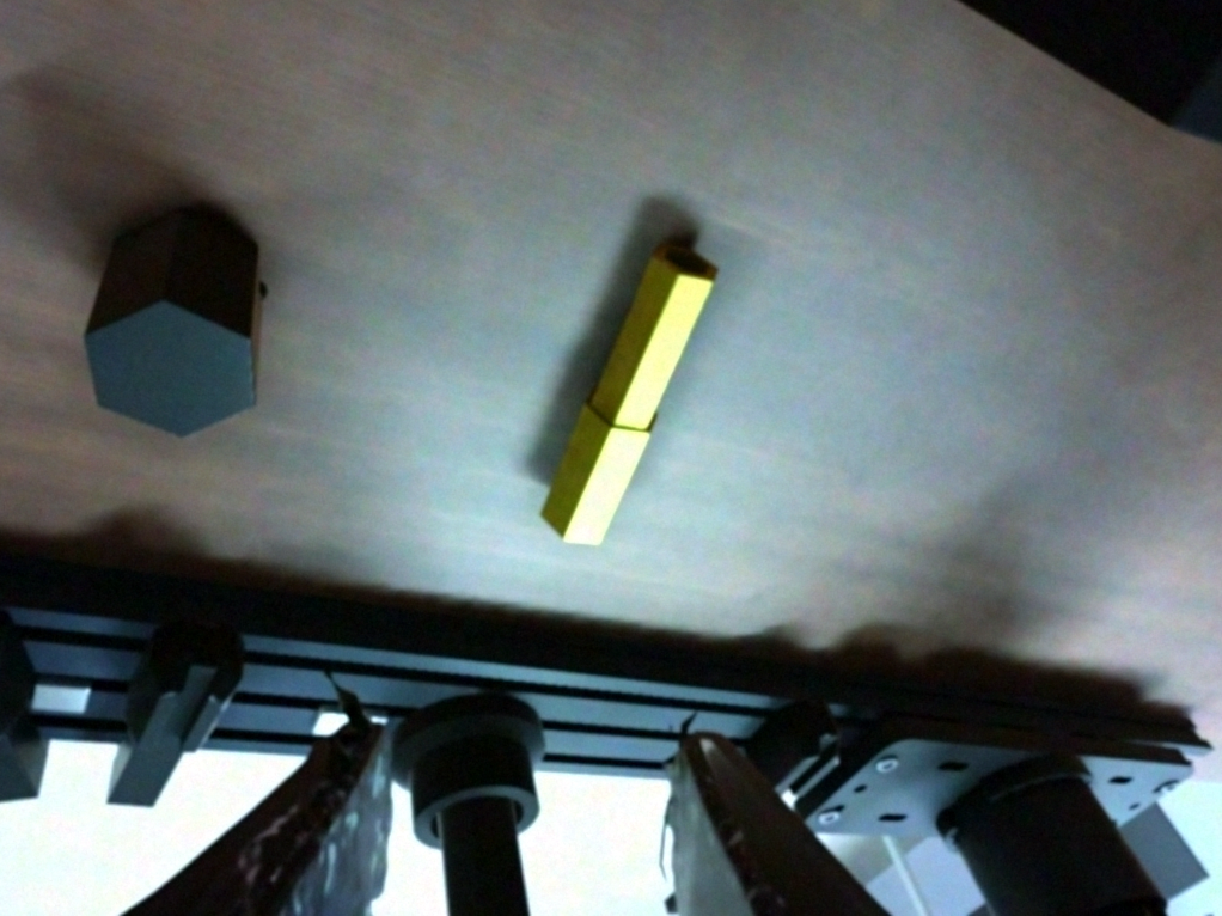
Question: The plug spanner — how long is it?
A: 0.05 m
B: 0.09 m
C: 0.03 m
D: 0.14 m
Answer: B

Question: How long would the dark hexagonal prism be if I held it up to a ruler?
A: 0.02 m
B: 0.05 m
Answer: B

Question: If you measured straight from the dark hexagonal prism located at (172,316) to the plug spanner located at (584,482) with a ruler, what would you get?
A: 0.06 m
B: 0.23 m
C: 0.44 m
D: 0.12 m
Answer: D

Question: Which one's further back, the plug spanner or the dark hexagonal prism?
A: the dark hexagonal prism
B: the plug spanner
Answer: B

